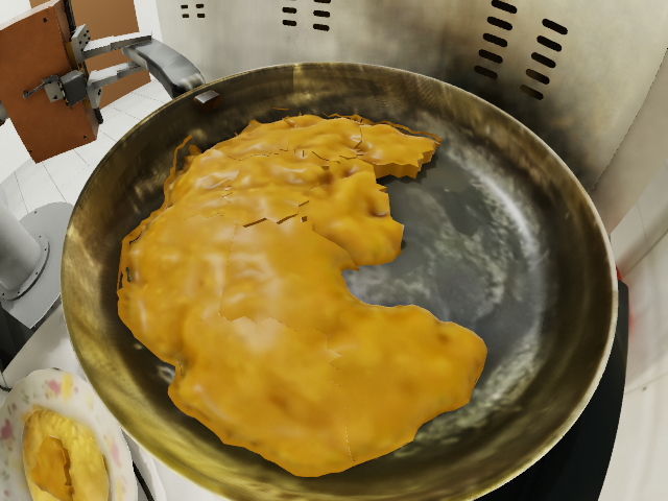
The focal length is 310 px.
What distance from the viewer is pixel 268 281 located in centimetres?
13.5

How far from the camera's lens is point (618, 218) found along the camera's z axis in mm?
238

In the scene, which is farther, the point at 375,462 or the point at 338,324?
the point at 338,324

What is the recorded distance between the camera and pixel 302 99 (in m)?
0.230

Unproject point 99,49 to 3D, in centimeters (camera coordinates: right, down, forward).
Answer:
(-20.8, -17.8, 18.0)

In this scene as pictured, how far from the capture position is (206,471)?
0.062 m

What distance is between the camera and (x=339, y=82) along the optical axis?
22.7 cm

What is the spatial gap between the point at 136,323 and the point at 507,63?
341mm

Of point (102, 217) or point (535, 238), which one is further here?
point (535, 238)

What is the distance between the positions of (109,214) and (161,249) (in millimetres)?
38

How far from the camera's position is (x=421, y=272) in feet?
0.506

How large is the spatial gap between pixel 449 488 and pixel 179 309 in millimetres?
123

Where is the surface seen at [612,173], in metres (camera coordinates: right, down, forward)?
(0.279, -0.077, 0.218)

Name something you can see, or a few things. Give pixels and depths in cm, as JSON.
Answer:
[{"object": "frying pan", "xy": [552, 256], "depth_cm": 14.8}]

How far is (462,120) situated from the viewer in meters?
0.211

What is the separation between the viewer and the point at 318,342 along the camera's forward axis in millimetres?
120

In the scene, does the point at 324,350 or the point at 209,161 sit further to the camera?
the point at 209,161

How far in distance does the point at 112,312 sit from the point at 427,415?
13.7 centimetres
